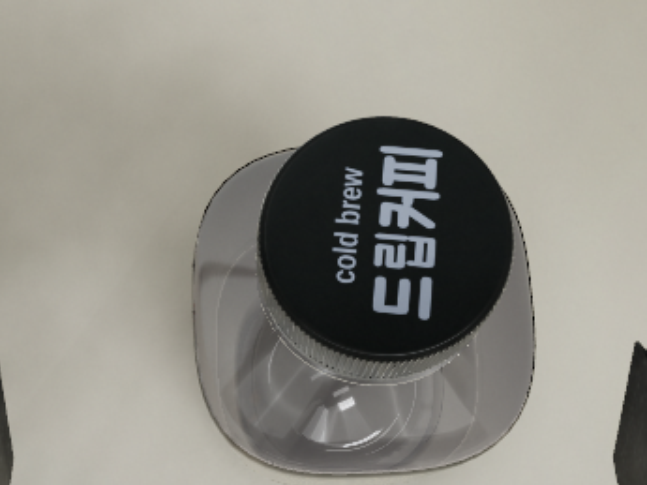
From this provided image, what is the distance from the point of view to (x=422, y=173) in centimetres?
15.8

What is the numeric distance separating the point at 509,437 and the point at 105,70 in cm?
17.4

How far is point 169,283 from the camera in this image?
0.32 meters

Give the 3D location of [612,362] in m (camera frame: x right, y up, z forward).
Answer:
(0.089, -0.037, 0.319)

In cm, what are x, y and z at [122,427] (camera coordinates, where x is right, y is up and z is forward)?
(-6.1, -5.6, 30.8)

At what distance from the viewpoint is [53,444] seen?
306 millimetres

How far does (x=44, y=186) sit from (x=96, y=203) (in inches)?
0.71

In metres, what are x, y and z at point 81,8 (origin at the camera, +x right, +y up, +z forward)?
(-0.080, 0.078, 0.345)

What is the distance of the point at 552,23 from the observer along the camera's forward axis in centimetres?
34.9

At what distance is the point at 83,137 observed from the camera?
333 mm

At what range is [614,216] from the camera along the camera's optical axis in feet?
1.09

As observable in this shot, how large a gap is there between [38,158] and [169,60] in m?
0.05

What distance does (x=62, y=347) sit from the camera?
31.4cm

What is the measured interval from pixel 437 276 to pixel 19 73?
0.741 ft

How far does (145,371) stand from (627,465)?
0.671 feet

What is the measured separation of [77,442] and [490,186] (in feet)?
0.63

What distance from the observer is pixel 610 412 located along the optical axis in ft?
1.03

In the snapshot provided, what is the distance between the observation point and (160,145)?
0.33 metres
